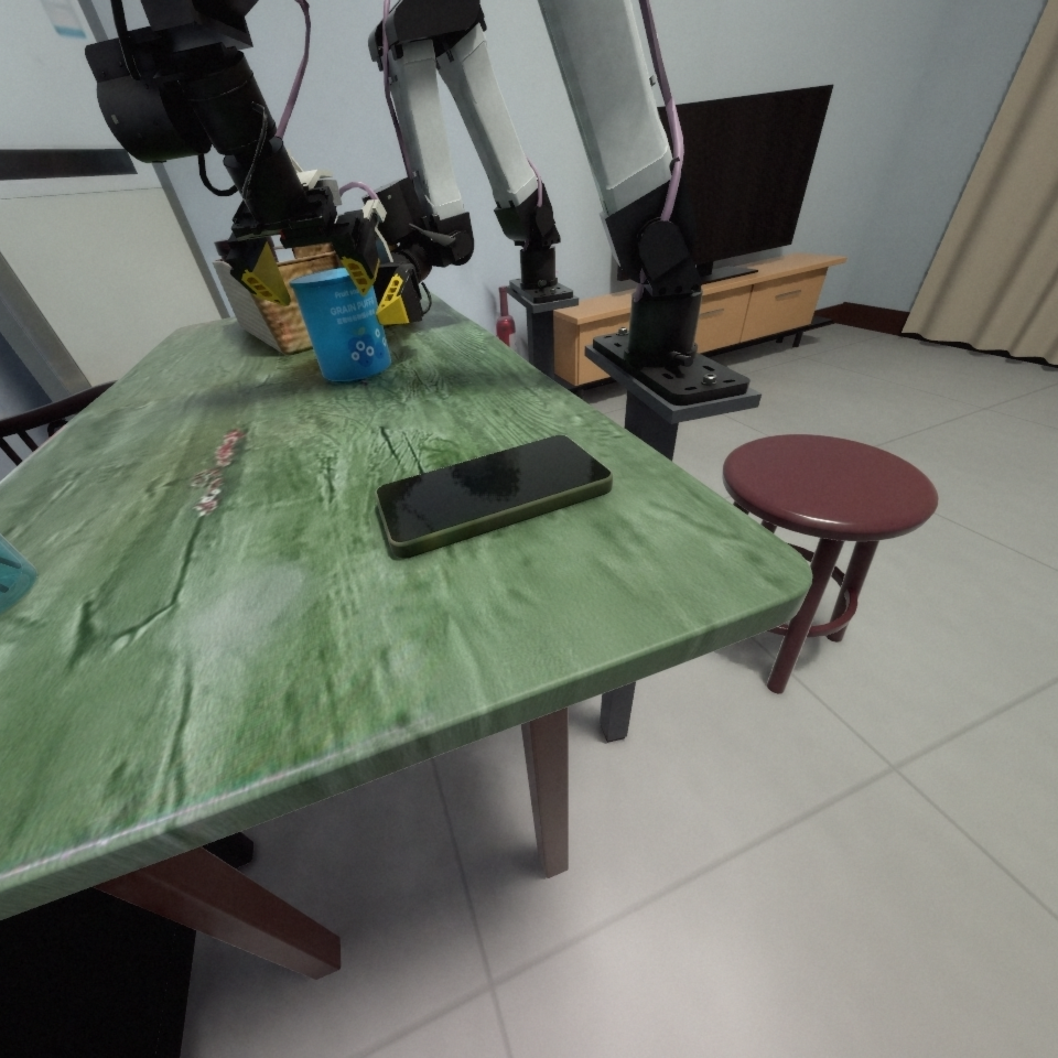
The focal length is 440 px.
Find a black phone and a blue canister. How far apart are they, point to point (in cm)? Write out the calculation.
Black phone: pixel (474, 492), depth ≈ 31.0 cm
Blue canister: pixel (354, 330), depth ≈ 54.2 cm
Offset in the image plane ≈ 26.8 cm
Depth offset = 54.2 - 31.0 = 23.2 cm
Total distance = √(offset in the image plane² + depth offset²) = √(26.8² + 23.2²) = 35.4 cm
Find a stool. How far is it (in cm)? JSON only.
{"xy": [754, 475], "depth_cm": 81.6}
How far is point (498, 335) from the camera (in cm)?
192.0
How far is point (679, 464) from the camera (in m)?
1.687
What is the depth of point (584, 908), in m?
0.710
